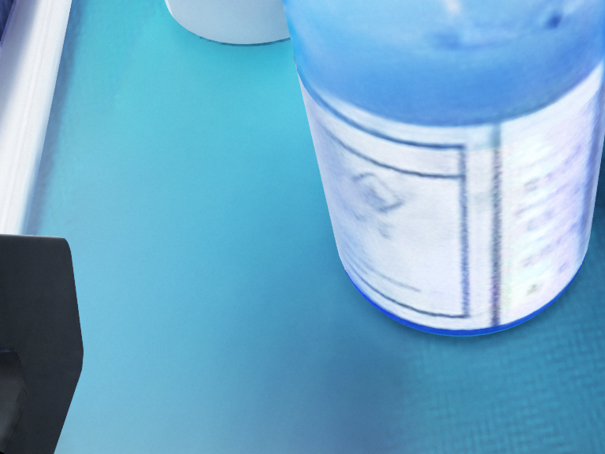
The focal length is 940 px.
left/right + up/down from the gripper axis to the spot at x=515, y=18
right 0.9 cm; up 2.3 cm

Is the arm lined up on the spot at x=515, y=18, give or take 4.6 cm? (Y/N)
Y

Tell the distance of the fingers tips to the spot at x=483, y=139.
about 5.4 cm

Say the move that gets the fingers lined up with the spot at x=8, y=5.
left 11.9 cm; up 0.9 cm

